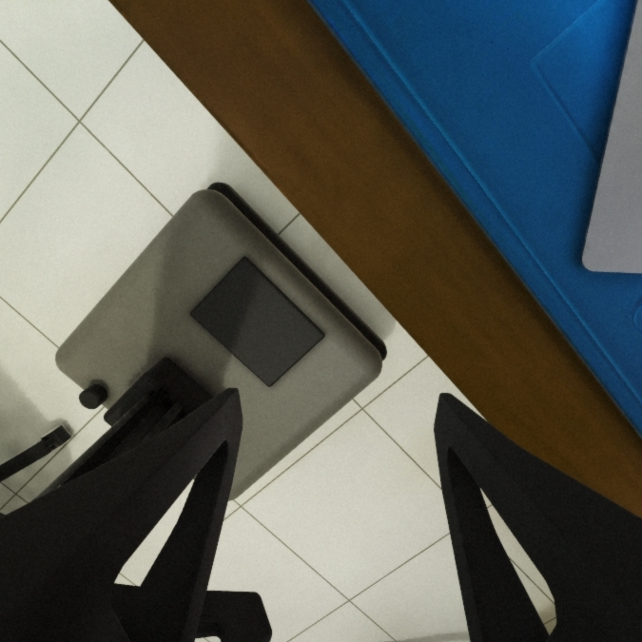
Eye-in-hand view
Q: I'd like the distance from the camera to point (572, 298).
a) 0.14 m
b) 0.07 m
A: a
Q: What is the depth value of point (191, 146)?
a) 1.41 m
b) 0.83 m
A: b
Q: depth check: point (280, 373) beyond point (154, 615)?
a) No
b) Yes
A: b
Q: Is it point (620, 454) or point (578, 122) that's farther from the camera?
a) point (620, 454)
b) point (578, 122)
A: a
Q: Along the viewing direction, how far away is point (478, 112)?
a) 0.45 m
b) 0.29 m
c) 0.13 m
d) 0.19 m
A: c
